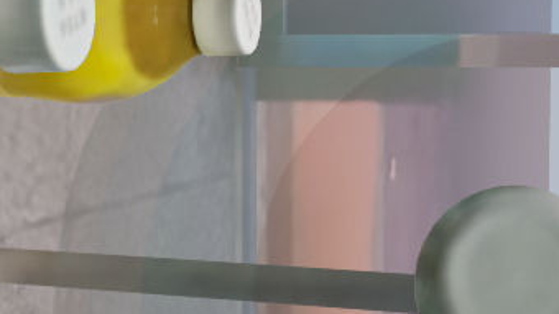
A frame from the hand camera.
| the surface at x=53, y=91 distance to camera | 472 mm |
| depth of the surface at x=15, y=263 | 747 mm |
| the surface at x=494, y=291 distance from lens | 586 mm |
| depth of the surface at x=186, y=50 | 467 mm |
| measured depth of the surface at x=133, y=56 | 459 mm |
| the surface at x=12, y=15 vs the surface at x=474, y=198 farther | the surface at x=474, y=198 |
